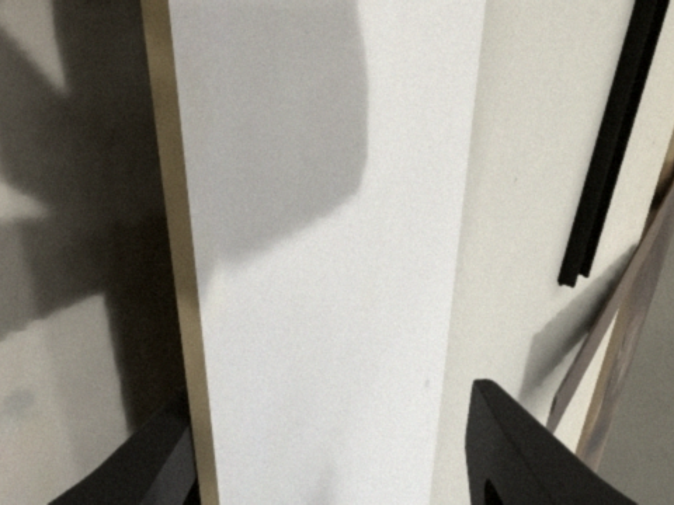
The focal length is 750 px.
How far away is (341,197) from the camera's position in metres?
0.120

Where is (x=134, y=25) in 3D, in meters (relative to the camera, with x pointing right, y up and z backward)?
(-0.029, 0.033, -0.108)

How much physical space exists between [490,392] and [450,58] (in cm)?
8.8

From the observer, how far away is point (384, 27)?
0.399 feet

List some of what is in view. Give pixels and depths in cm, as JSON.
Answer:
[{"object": "black drawer slide", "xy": [601, 169], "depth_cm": 32.5}]

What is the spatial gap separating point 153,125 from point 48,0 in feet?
0.085

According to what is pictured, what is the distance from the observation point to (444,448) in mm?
290

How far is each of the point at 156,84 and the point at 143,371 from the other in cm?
7.4

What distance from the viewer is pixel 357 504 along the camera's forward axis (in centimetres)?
17.6

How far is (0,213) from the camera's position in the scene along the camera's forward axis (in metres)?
0.100

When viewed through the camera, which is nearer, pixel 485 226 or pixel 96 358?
pixel 96 358

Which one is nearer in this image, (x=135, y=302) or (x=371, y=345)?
(x=135, y=302)

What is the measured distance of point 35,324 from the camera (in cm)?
11.0

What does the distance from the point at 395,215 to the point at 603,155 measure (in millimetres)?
201

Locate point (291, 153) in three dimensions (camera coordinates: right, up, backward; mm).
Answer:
(-6, 13, -98)

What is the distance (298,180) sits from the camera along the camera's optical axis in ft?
0.335

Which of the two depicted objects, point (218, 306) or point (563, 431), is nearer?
point (218, 306)

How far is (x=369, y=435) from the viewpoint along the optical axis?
0.567ft
